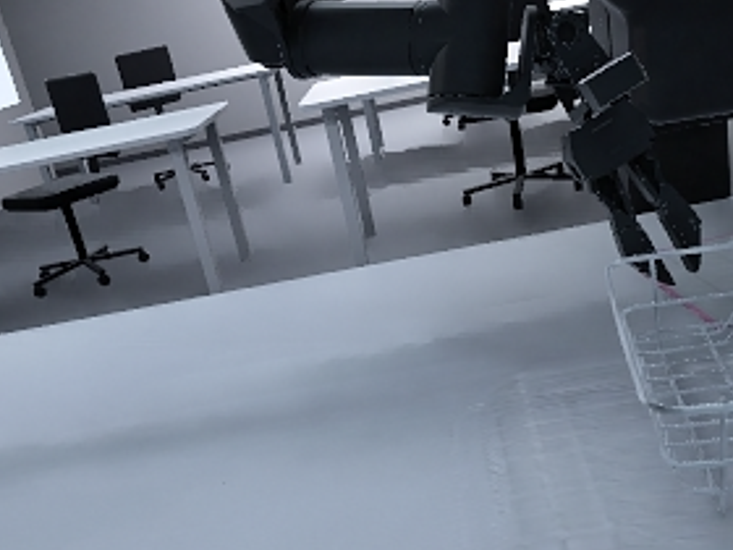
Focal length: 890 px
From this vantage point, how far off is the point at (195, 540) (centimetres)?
Looks like 69 centimetres.

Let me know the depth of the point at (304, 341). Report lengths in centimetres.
Close to 106 centimetres.

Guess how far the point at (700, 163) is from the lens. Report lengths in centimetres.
Its depth is about 130 centimetres.

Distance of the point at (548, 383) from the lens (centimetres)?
82 centimetres from the camera.

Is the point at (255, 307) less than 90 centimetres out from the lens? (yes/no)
No

